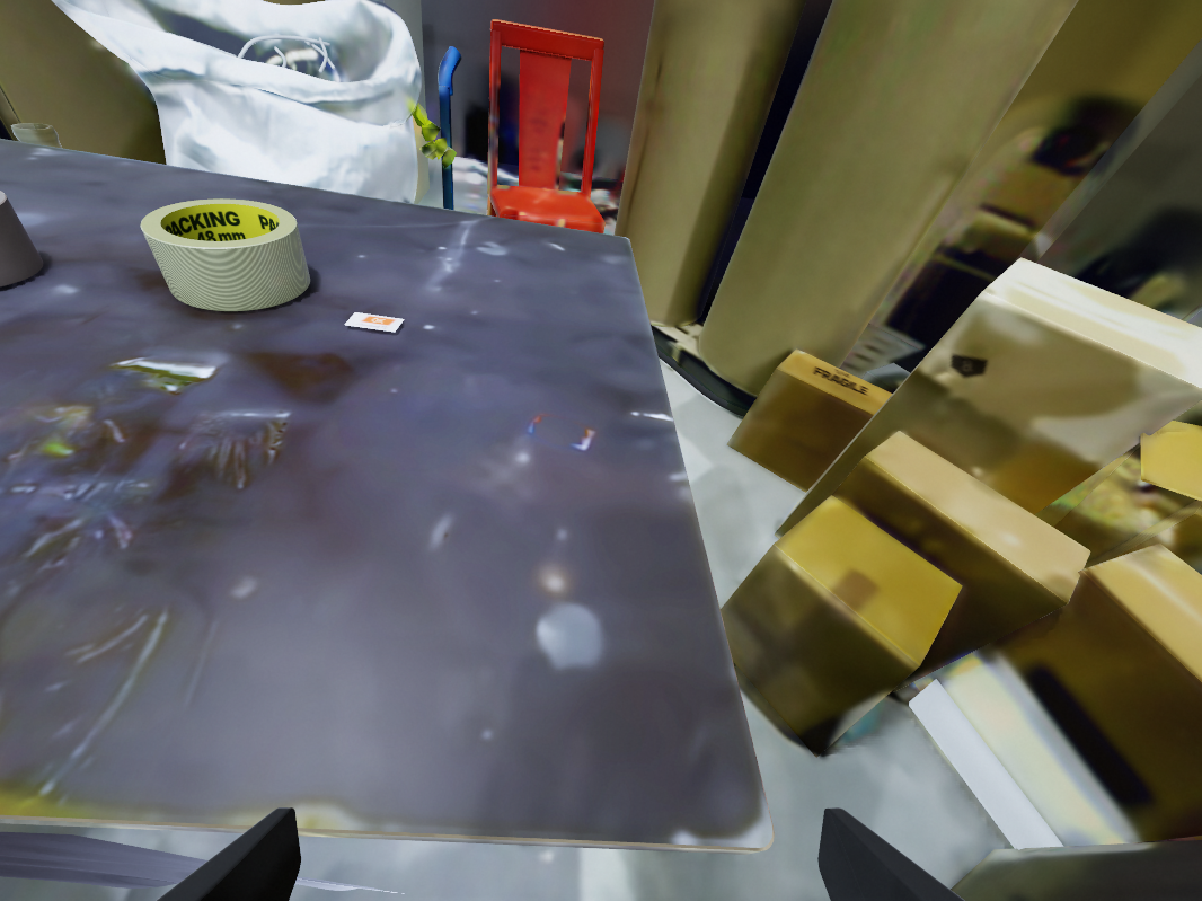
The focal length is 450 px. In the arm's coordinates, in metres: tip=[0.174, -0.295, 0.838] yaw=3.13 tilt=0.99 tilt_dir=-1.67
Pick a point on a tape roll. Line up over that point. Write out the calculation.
Tape roll: pixel (220, 244)
Going straight down, the gripper lands: below the picture
Gap right in the picture ≈ -0.235 m
Gap up in the picture ≈ 0.319 m
Picture right, in the arm's axes = (cos(yaw), sin(yaw)) = (cos(3.13), sin(3.13)) = (-1.000, 0.012)
Picture up, in the arm's axes = (-sin(yaw), cos(yaw)) = (-0.012, -1.000)
Move = gap right × picture right + gap up × picture up = -0.235 × (-1.000, 0.012) + 0.319 × (-0.012, -1.000) = (0.231, -0.322) m
New position = tip + move = (0.174, -0.295) + (0.231, -0.322) = (0.405, -0.617) m
Length of the move = √(0.231² + (-0.322)²) = 0.396 m
Lined up to begin with (within 0.02 m)? 0.396 ≥ 0.02, so no
